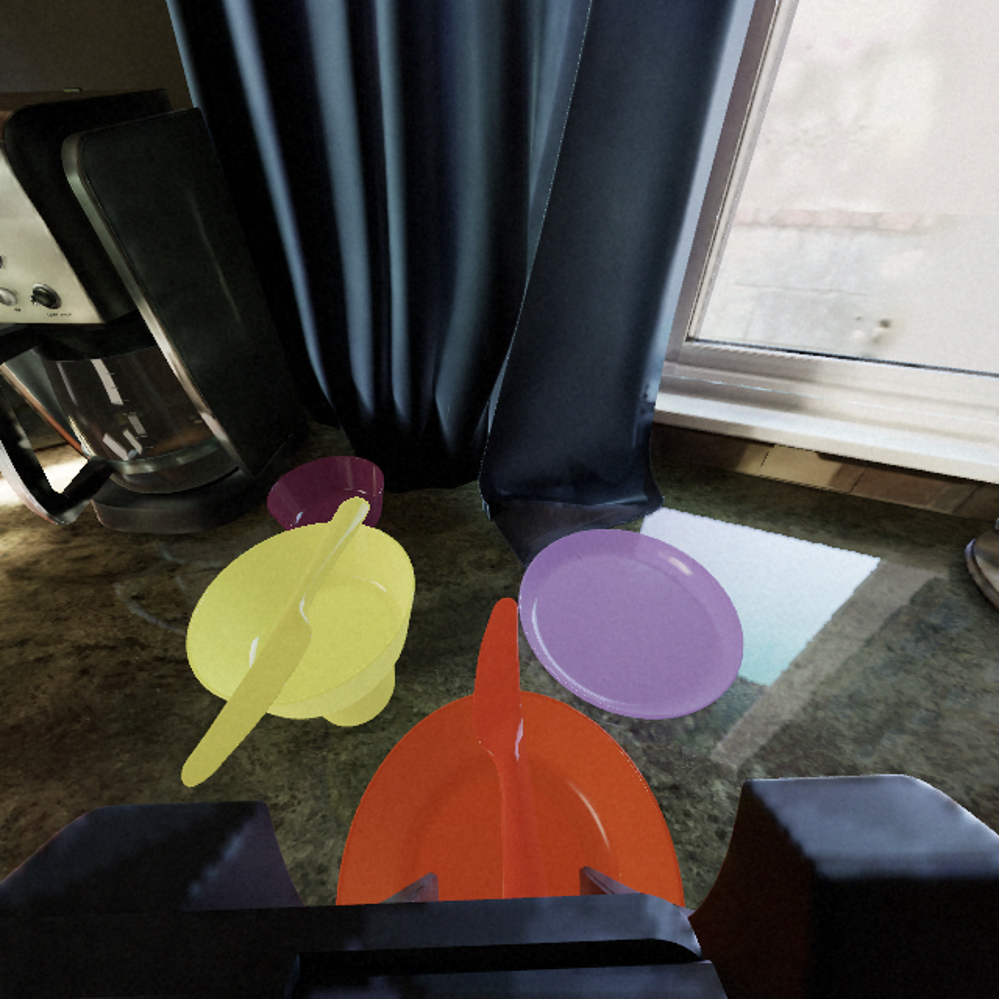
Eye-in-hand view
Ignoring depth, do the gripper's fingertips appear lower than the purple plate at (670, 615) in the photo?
Yes.
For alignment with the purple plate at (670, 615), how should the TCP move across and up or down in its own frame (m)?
The in-plane displacement from the gripper axis to the purple plate at (670, 615) amounts to 0.154 m to the right and 0.023 m down.
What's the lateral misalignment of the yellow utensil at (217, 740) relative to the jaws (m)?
Roughly 0.122 m to the left for the yellow utensil at (217, 740).
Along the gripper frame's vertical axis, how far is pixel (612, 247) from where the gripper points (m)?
For the arm to point straight at pixel (612, 247), its up/down shift in the tool frame is 0.287 m up.
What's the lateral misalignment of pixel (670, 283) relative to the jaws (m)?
Roughly 0.139 m to the right for pixel (670, 283).
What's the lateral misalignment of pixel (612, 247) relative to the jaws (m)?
Roughly 0.092 m to the right for pixel (612, 247).
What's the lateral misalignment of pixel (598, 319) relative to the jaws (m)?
Roughly 0.087 m to the right for pixel (598, 319).
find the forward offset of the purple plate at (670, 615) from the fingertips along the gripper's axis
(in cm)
Something like 24.9 cm.
